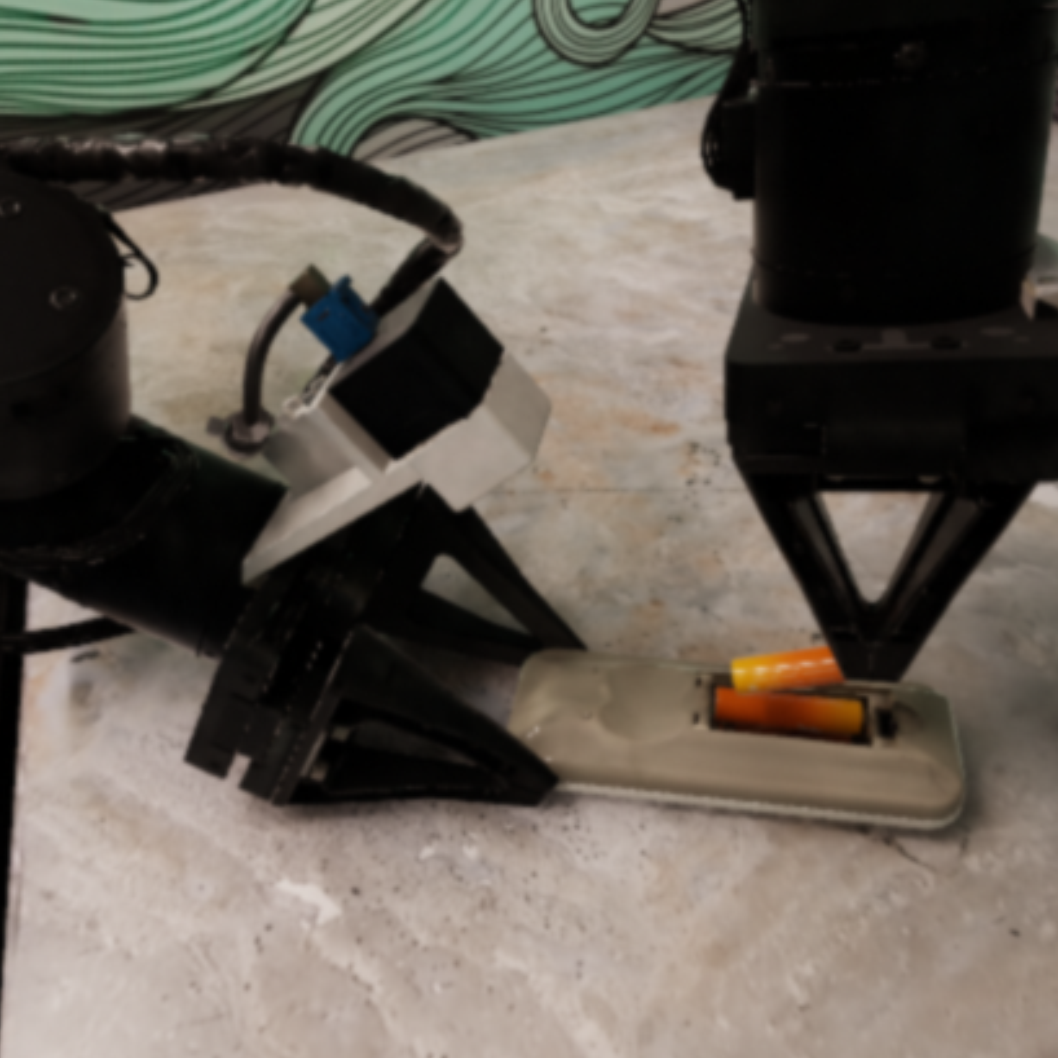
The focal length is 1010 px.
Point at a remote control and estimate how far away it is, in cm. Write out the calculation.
Location: (911, 754)
Opposite edges: (510, 714), (961, 759)
Apparent size = √((961 - 510)² + (759 - 714)²) = 453 px
Physical size ≈ 13.0 cm
Distance from the camera = focal length × physical size / apparent size = 1010 × 13.0 / 453 = 29.0 cm
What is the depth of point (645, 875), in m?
0.285
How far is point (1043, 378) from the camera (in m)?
0.183
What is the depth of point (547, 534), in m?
0.409
